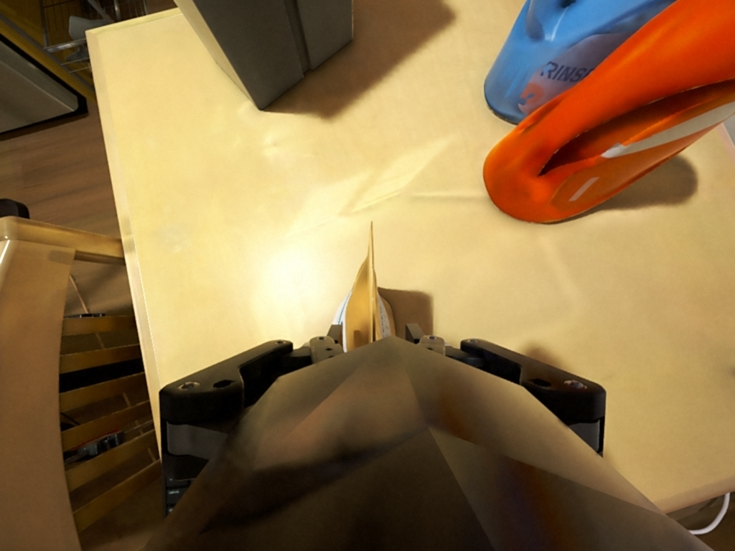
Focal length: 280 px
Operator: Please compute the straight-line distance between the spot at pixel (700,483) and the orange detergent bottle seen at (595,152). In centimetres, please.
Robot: 43.2 centimetres.
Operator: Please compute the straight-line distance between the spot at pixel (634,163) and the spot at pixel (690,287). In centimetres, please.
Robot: 22.8 centimetres.
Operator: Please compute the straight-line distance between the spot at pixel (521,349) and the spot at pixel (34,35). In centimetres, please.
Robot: 192.2 centimetres.
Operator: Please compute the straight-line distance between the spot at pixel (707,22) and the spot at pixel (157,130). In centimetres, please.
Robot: 58.2 centimetres.
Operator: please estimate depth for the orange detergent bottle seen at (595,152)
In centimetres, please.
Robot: 27.4 centimetres.
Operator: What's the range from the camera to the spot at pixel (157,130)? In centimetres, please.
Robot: 41.0 centimetres.
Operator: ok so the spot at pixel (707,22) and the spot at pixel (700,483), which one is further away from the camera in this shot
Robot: The spot at pixel (700,483).
